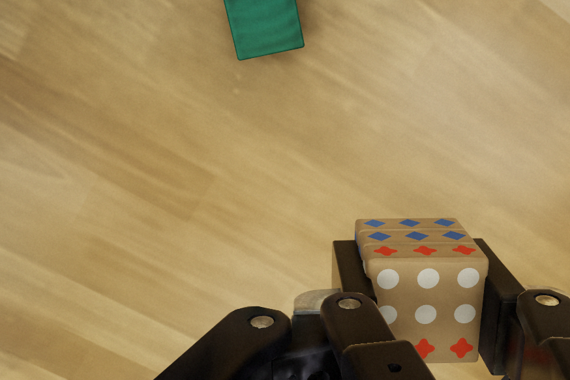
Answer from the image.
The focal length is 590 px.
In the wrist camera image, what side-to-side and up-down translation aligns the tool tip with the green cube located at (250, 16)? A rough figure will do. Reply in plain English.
You'd go 5 cm to the left and 7 cm up.
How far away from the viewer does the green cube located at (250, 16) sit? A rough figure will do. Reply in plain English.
I'd estimate 21 cm.
